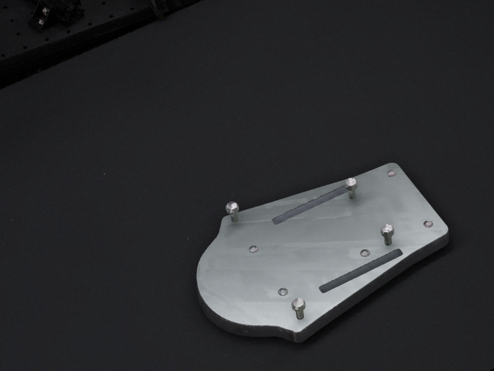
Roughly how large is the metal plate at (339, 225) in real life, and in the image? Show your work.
Real size ≈ 28.5 cm
Edges: (204, 313), (407, 176)
Apparent size = √((407 - 204)² + (313 - 176)²) = 245 px
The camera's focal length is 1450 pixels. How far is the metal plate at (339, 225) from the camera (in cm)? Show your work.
Distance from the camera = focal length · real size / apparent size = 1450 · 28.5 / 245 = 168.7 cm
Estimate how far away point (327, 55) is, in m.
1.831
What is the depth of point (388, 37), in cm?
184.3
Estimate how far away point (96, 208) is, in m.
1.700
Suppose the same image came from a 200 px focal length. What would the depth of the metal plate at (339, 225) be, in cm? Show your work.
Distance from the camera = focal length · real size / apparent size = 200 · 28.5 / 245 = 23.3 cm
